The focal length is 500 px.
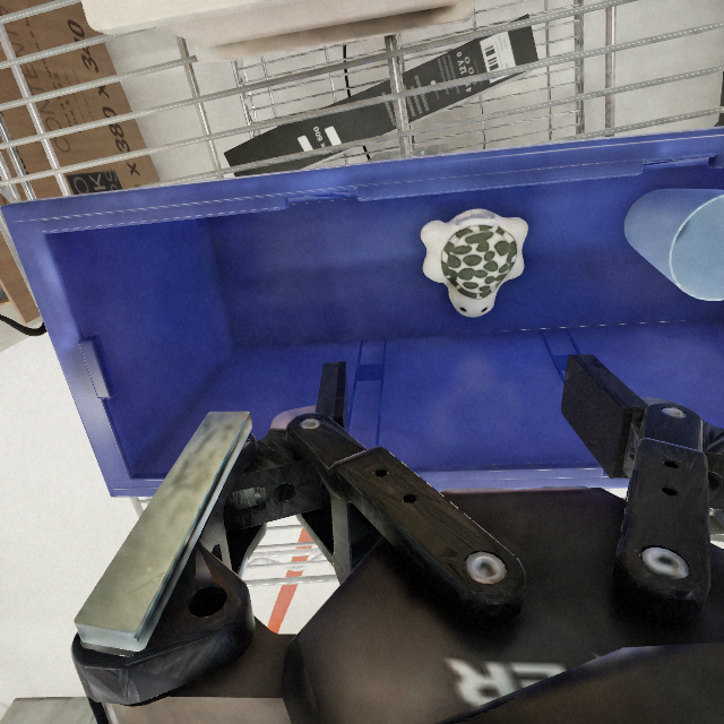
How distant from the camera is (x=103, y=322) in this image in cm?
21.9

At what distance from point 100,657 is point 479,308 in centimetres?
27.0

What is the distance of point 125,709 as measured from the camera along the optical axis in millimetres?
68

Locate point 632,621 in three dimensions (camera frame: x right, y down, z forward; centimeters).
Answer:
(3.8, 3.6, 7.0)

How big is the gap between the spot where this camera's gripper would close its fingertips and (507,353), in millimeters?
147

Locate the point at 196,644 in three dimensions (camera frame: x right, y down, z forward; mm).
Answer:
(-23, 39, 68)

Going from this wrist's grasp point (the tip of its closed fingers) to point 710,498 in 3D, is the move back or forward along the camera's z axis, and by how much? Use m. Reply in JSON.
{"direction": "back", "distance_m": 0.055}

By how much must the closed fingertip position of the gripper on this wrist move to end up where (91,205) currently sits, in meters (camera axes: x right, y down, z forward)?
(-0.129, -0.062, 0.010)

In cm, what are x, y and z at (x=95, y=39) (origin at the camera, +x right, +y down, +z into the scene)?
(-15.0, -18.2, 28.1)

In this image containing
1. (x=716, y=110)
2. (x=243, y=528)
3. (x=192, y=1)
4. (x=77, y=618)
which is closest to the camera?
(x=77, y=618)

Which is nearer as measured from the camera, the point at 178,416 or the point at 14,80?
the point at 178,416

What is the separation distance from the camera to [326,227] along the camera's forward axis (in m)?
0.309

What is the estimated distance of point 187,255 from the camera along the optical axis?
11.46 inches

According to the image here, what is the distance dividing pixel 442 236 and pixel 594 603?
235 millimetres

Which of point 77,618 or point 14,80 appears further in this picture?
point 14,80

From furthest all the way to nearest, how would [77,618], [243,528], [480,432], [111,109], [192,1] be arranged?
[111,109] > [480,432] > [192,1] > [243,528] > [77,618]

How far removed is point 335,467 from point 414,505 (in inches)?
0.75

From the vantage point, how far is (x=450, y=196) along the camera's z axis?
0.294 meters

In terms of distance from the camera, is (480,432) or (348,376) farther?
(348,376)

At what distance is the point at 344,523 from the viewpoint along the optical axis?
0.326 feet

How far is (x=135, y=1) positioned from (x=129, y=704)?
21.0cm

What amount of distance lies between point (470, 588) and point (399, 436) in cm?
18.0

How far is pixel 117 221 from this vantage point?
7.22 inches

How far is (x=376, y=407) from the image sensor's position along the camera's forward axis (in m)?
0.272

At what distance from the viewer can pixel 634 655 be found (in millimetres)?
42

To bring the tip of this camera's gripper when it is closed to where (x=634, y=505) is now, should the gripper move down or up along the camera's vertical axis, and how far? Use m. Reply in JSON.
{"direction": "down", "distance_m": 0.019}

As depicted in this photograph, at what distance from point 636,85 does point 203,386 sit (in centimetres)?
29.6
